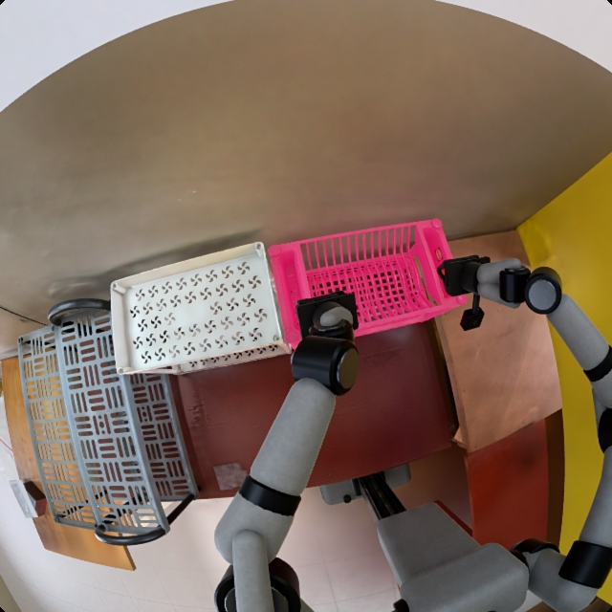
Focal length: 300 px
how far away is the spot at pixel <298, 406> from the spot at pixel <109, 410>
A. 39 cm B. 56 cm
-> B
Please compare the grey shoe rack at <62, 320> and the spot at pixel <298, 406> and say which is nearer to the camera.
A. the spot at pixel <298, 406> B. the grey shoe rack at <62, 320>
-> A
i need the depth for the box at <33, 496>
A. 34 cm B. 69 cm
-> B
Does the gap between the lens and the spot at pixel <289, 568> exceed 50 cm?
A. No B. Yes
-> A
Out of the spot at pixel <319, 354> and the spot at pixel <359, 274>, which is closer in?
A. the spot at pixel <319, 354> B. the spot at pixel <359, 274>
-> A
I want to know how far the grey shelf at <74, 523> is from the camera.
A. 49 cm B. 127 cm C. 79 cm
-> A
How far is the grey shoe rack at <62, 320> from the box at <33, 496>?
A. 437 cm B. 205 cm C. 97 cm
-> C
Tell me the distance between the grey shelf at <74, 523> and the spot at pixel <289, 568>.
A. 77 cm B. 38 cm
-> A
